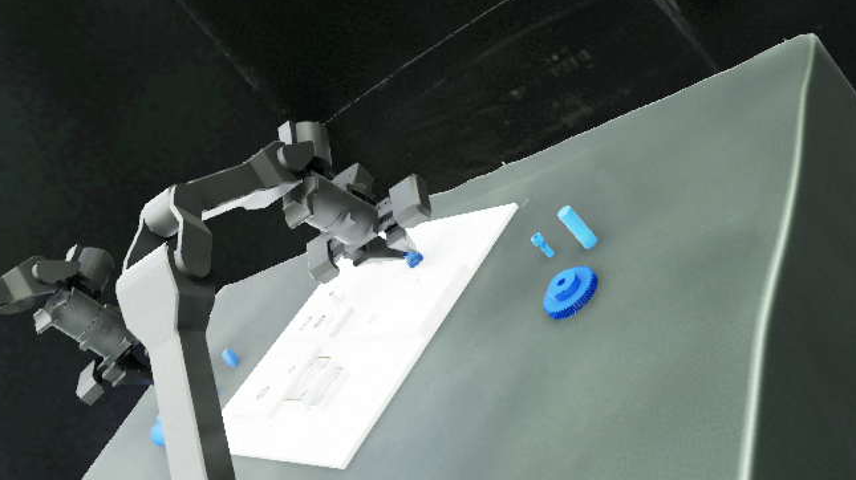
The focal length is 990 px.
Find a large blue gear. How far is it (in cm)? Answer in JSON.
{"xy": [584, 279], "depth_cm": 99.0}
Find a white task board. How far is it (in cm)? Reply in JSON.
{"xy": [304, 398], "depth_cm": 117.0}
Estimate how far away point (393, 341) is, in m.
1.172
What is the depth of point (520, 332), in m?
1.011
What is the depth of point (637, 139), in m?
1.180
